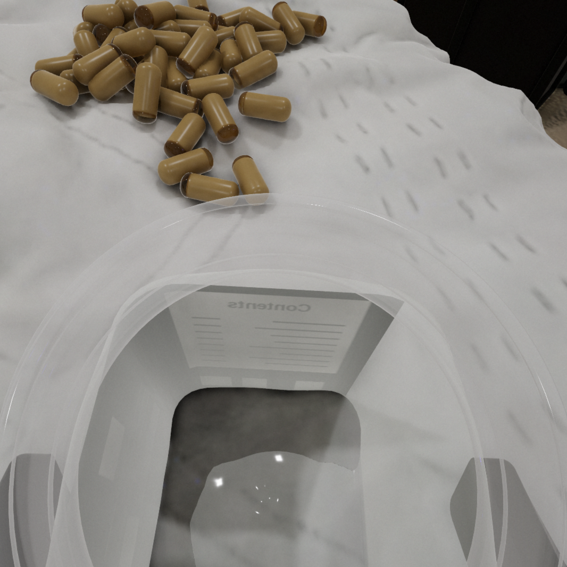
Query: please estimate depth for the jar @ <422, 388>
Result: approximately 9.5 centimeters
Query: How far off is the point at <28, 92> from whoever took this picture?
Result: approximately 19.9 centimeters
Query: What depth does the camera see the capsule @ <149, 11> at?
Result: approximately 20.8 centimeters
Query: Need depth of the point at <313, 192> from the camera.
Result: approximately 19.0 centimeters
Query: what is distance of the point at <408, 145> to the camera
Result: approximately 19.4 centimeters
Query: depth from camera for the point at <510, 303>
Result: approximately 15.9 centimeters
